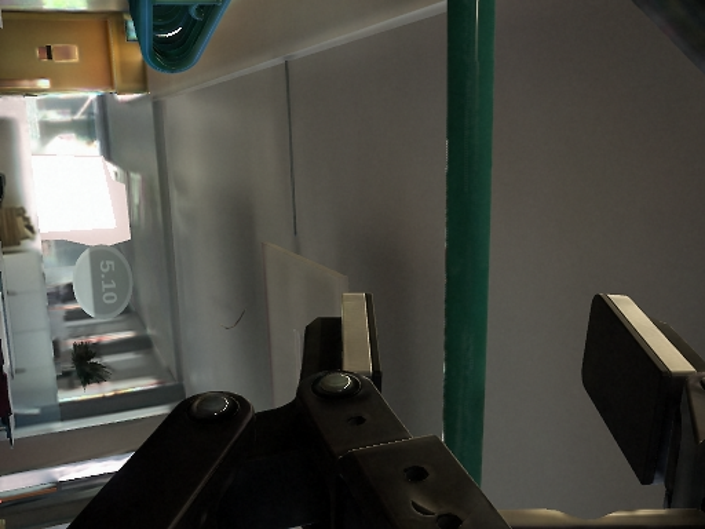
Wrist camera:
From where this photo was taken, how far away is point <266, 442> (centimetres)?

~11.5 centimetres

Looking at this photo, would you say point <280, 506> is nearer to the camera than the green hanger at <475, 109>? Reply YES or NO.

YES

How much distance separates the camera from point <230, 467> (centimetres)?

~10.6 centimetres

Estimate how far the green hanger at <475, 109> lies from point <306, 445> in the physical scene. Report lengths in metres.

~0.069 metres

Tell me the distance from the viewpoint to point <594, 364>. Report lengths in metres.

~0.162 metres

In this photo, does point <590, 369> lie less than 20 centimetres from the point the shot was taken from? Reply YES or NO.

YES

